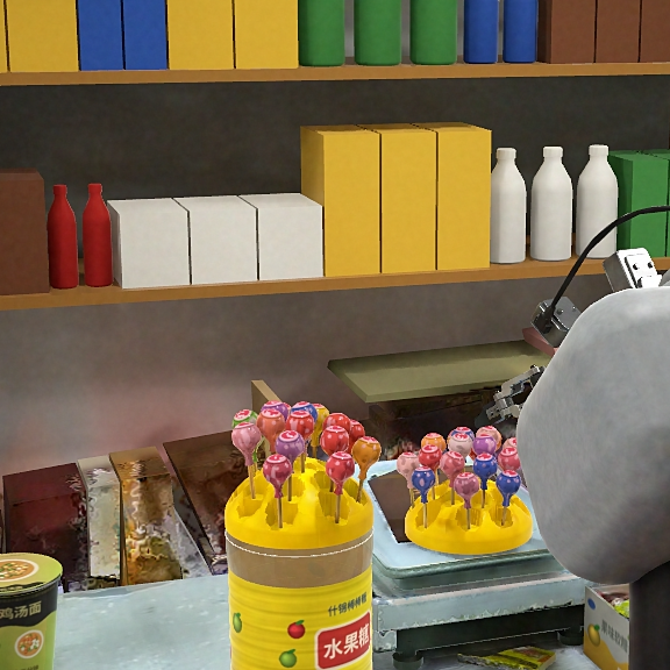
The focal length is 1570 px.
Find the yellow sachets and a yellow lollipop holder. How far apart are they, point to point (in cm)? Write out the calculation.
Yellow sachets: at (540, 660), depth ≈ 164.4 cm
Yellow lollipop holder: at (435, 519), depth ≈ 167.4 cm
Offset across the image ≈ 18.0 cm
Depth offset = 167.4 − 164.4 = 3.0 cm
Straight-line distance = √(offset across the image² + depth offset²) = √(18.0² + 3.0²) = 18.2 cm
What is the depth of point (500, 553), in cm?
165.1
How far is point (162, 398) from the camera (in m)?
2.672
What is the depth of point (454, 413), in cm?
274.1
